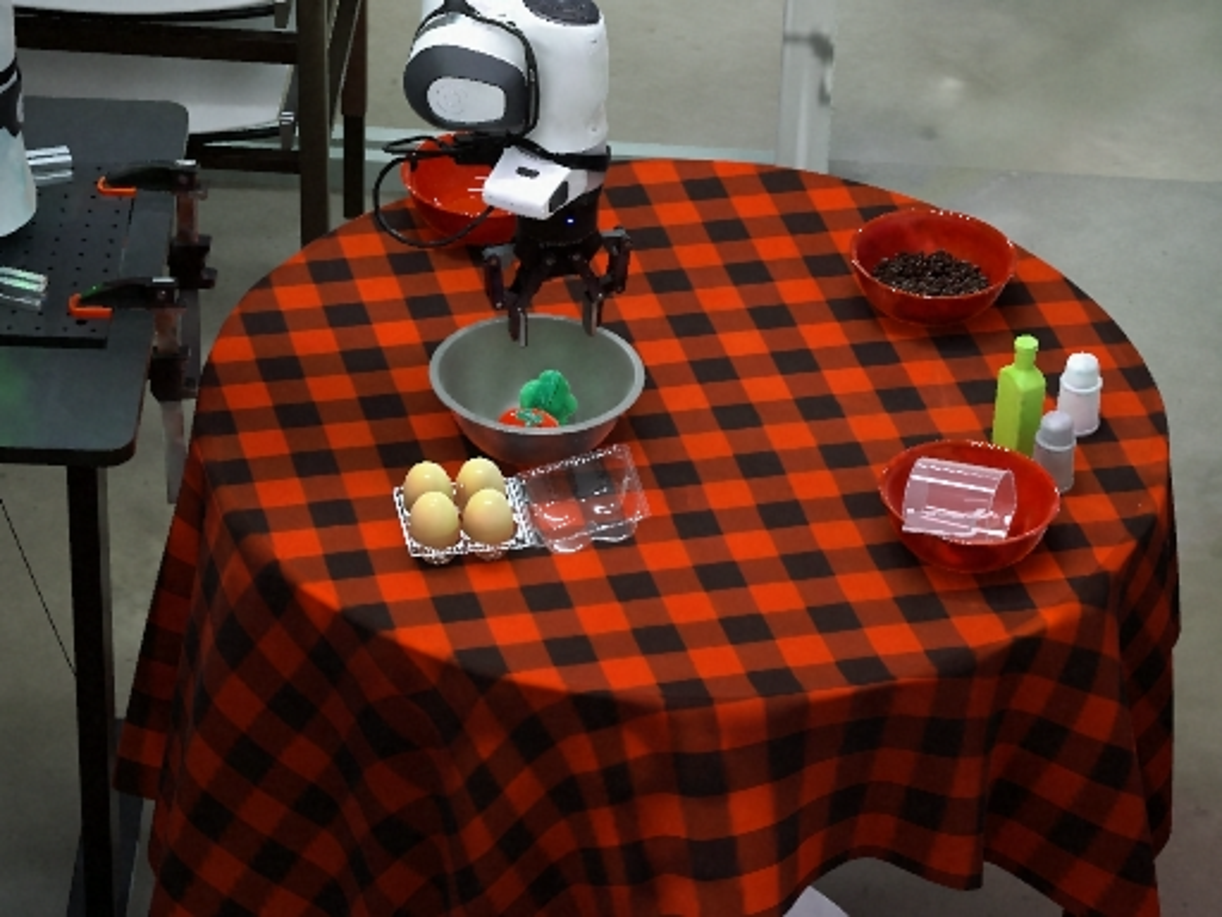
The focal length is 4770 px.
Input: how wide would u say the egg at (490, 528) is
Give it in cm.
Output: 4
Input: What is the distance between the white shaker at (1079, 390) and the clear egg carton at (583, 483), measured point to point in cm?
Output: 48
